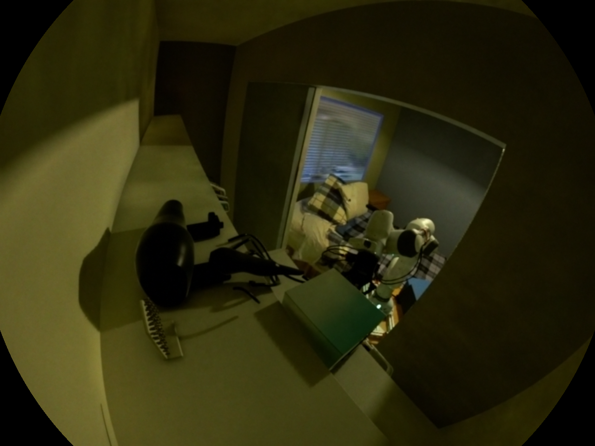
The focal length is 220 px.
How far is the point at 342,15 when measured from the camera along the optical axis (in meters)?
0.62

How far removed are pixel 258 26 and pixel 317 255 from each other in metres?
2.09

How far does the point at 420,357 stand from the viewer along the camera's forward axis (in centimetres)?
60.4

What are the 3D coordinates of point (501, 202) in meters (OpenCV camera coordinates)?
(0.507, -0.051, 0.370)

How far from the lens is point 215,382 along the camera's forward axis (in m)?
0.20

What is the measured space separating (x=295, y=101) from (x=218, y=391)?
1162mm

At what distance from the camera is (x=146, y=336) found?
0.21m

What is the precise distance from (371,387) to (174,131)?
4.982 ft

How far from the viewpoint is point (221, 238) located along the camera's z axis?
0.42 meters

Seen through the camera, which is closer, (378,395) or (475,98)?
(378,395)

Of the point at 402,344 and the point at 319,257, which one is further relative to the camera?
the point at 319,257

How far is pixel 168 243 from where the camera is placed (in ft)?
0.79

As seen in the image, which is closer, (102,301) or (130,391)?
(130,391)

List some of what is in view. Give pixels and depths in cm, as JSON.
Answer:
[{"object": "sliding door", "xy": [275, 160], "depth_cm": 126.3}, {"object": "brush", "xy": [159, 332], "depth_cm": 18.2}]

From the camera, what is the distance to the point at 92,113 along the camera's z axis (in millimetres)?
229

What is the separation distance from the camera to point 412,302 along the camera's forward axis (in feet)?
3.63

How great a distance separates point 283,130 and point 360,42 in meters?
0.64

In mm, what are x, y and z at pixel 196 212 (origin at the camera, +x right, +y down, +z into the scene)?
(-237, -25, 476)
